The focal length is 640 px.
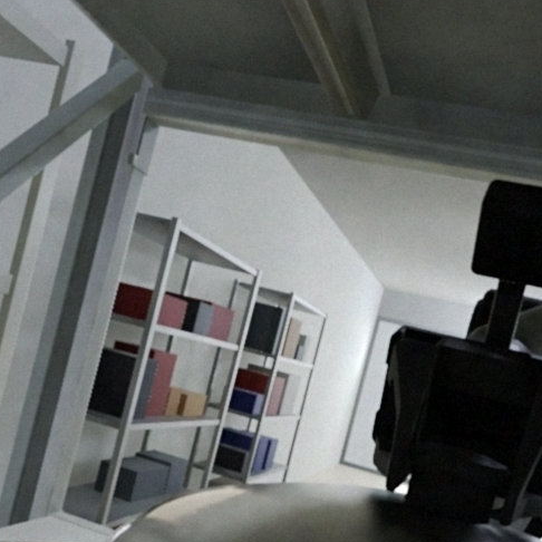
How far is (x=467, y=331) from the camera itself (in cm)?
44.4

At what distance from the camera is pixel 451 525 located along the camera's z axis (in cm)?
21.0

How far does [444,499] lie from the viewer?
0.22 metres

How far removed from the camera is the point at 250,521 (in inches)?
8.05

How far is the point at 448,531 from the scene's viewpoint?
20.4 centimetres

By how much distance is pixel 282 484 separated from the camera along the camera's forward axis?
260 mm

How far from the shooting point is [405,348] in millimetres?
289

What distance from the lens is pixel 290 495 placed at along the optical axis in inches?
9.15
